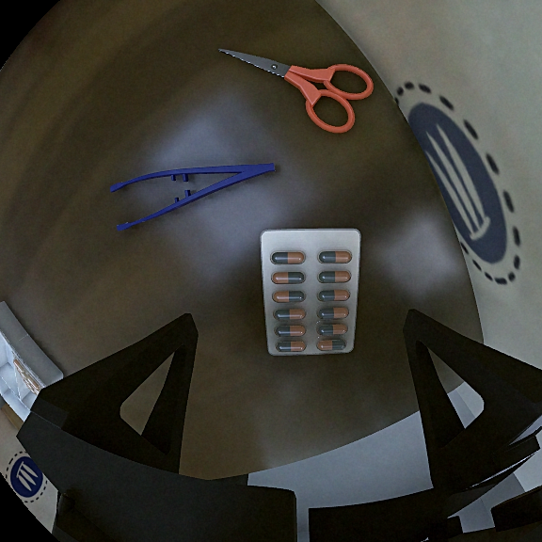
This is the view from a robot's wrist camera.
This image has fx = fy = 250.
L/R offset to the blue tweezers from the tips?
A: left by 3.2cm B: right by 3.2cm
A
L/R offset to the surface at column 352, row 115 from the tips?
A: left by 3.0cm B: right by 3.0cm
B
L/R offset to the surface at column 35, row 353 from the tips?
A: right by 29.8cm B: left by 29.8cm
B
